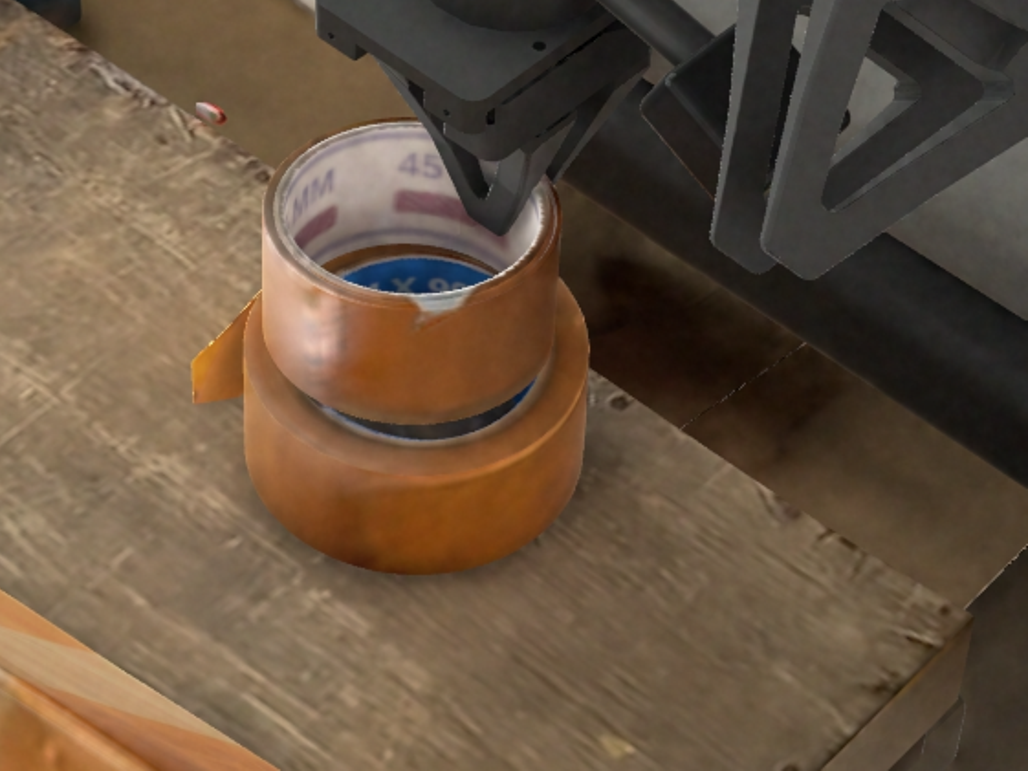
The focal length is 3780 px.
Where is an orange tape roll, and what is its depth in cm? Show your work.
Position in the image: (451, 372)
Edge pixels: (262, 271), (558, 271)
Apparent size = 558 − 262 = 296 px
True size ≈ 8.7 cm
Depth = focal length × true size ÷ apparent size = 3780 × 8.7 ÷ 296 = 111.1 cm
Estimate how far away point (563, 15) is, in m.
1.064
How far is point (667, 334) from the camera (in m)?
1.589
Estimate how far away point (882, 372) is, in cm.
147.8
